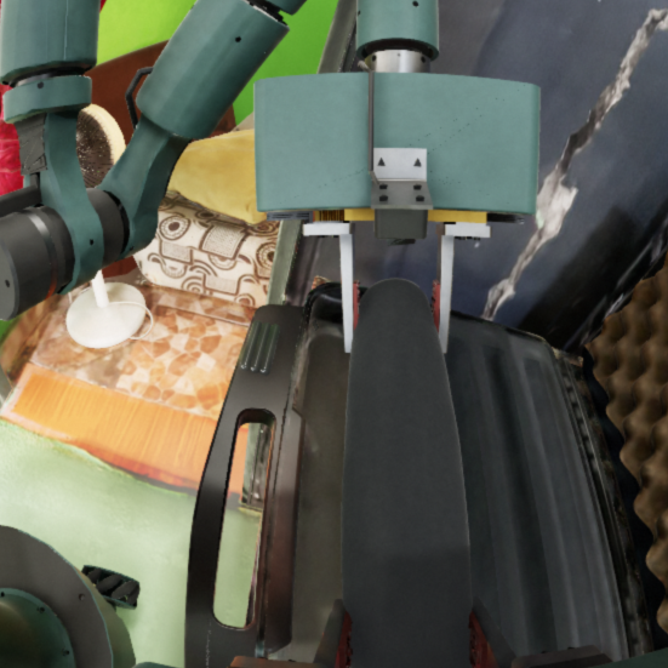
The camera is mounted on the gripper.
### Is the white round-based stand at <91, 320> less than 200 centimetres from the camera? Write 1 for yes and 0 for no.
1

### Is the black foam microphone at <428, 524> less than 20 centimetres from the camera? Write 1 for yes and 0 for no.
1

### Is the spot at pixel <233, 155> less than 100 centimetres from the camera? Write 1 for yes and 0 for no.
0

